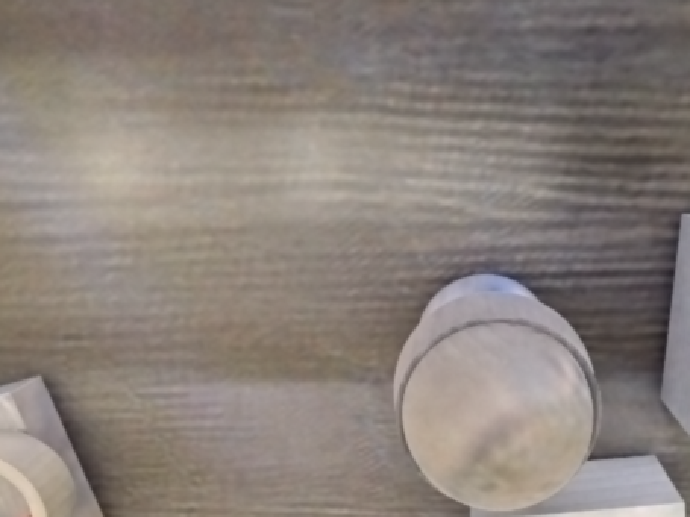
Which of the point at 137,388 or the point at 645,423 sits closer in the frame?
the point at 645,423

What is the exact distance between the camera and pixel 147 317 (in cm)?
21.4

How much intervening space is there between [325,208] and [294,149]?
1.9 cm

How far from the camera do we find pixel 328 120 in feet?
0.638

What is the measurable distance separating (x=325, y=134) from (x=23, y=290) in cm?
10.8

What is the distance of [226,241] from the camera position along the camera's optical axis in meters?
0.206

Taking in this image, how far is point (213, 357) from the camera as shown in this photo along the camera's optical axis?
0.214 meters

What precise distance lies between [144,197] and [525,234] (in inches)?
4.57

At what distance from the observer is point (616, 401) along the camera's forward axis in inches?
7.69

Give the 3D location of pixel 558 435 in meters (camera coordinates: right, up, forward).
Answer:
(0.043, -0.036, 0.123)

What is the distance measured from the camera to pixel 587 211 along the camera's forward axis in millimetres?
187

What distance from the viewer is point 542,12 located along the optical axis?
0.589 feet

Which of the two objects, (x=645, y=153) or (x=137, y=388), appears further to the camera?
(x=137, y=388)

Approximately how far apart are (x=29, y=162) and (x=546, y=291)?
0.161 metres

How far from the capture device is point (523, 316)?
5.44 inches

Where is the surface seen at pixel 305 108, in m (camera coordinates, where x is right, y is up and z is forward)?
(-0.011, 0.044, 0.195)
